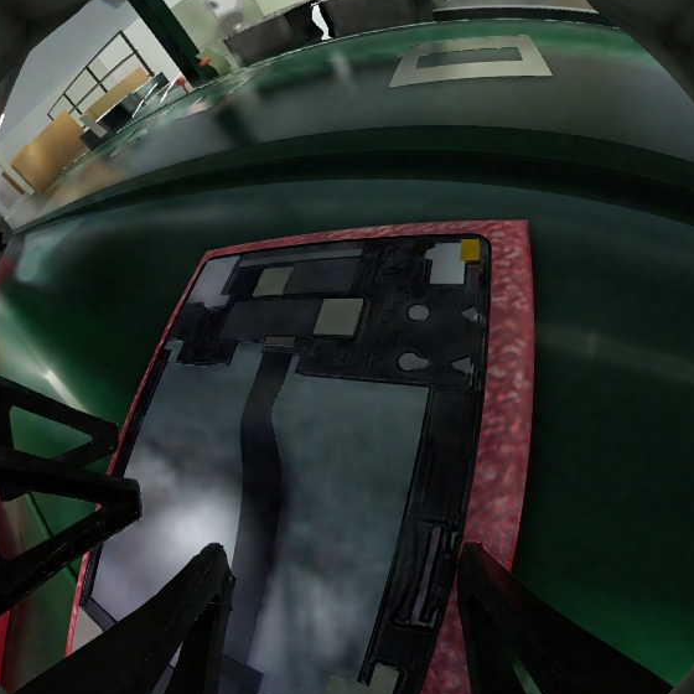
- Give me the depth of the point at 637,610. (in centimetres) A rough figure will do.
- Depth: 7 cm.
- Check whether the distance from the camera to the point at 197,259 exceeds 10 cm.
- Yes
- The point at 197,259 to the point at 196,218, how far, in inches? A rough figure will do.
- 2 in or so.
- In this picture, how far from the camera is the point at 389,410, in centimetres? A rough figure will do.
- It's about 12 cm away.
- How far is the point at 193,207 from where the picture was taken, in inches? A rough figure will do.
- It's 11 in away.
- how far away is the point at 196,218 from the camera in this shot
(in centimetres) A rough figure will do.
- About 27 cm.
